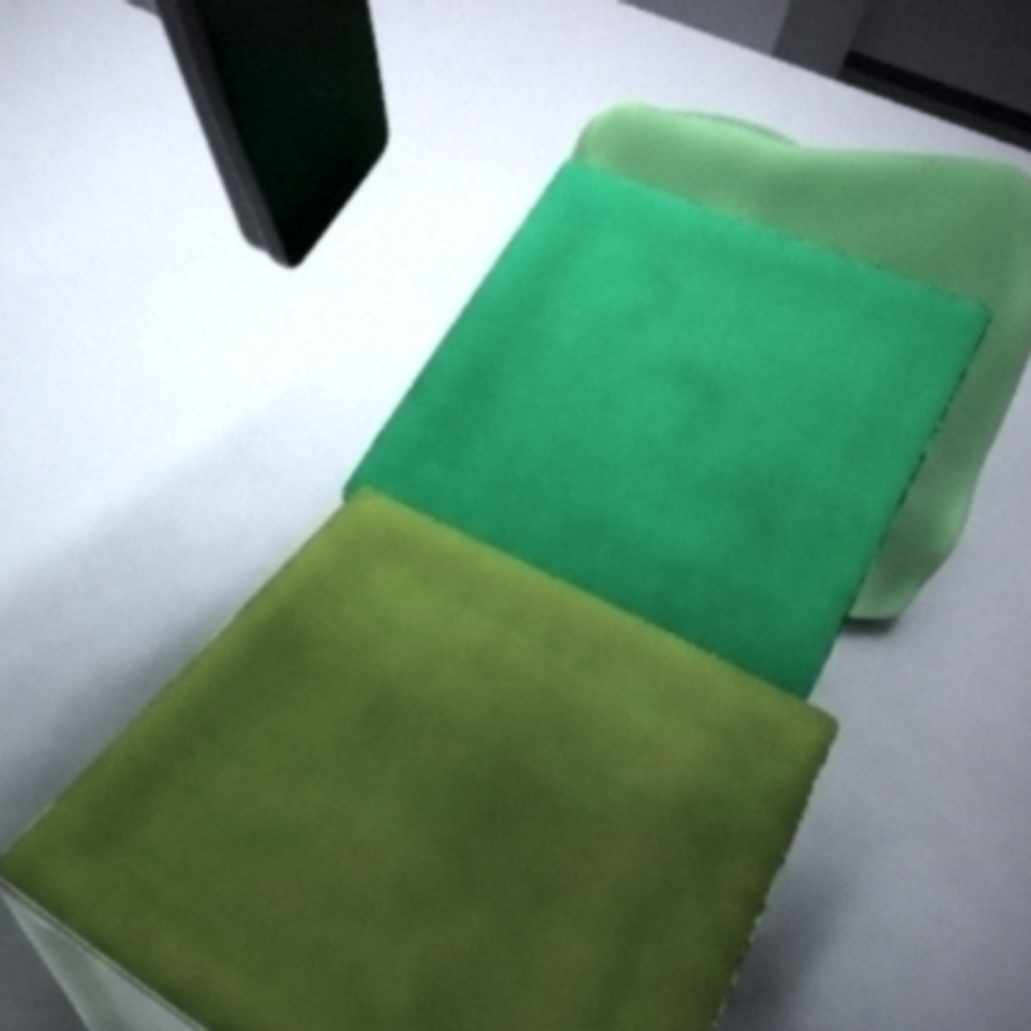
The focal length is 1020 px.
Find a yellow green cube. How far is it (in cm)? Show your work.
Position in the image: (457, 1006)
Edge pixels: (114, 740), (713, 1030)
Apparent size = √((713 − 114)² + (1030 − 740)²) = 666 px
True size ≈ 5.4 cm
Distance = focal length × true size / apparent size = 1020 × 5.4 / 666 = 8.3 cm
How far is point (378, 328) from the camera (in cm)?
21.9
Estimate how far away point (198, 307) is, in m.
0.218
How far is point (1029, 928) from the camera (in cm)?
14.3
